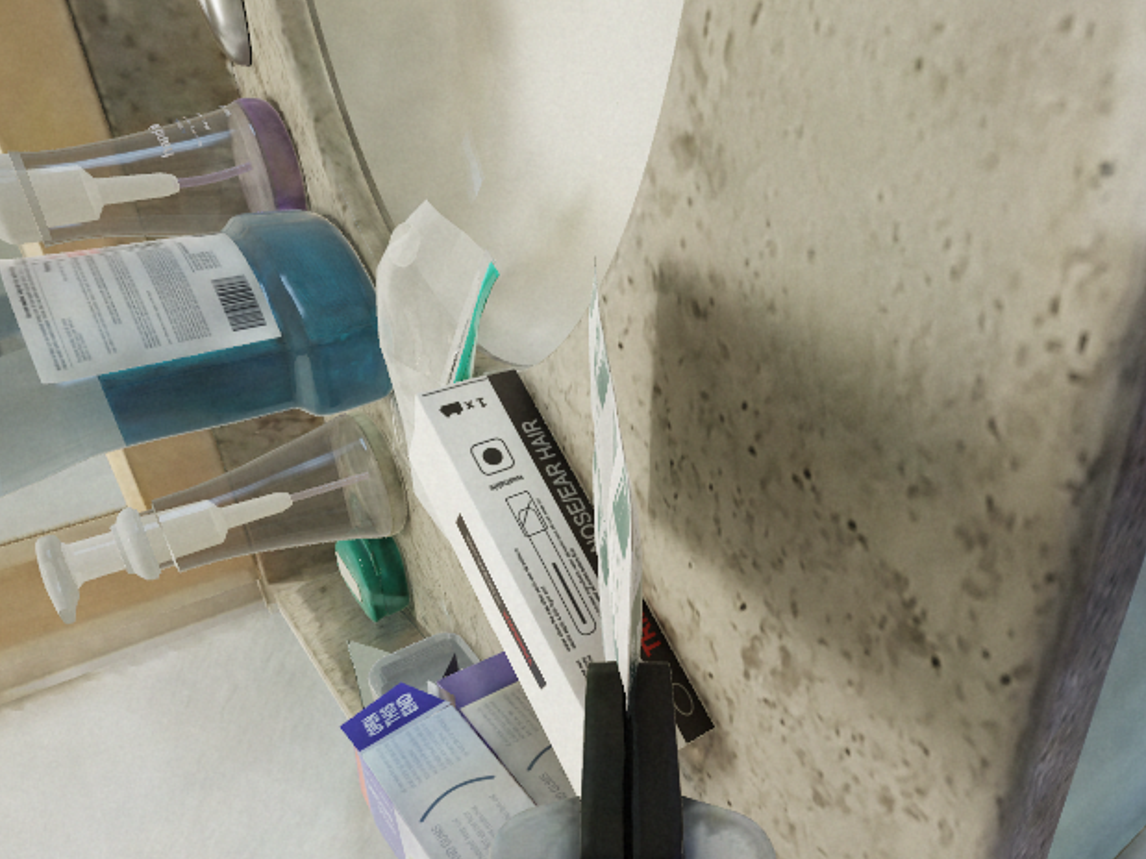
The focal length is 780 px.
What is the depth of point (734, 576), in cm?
23.5
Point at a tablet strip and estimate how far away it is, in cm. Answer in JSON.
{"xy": [617, 484], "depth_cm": 12.2}
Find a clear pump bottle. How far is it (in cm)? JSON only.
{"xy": [206, 528], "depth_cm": 44.3}
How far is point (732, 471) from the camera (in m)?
0.219
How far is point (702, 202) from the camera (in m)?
0.193
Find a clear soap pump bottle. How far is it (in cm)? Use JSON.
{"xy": [99, 199], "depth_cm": 40.8}
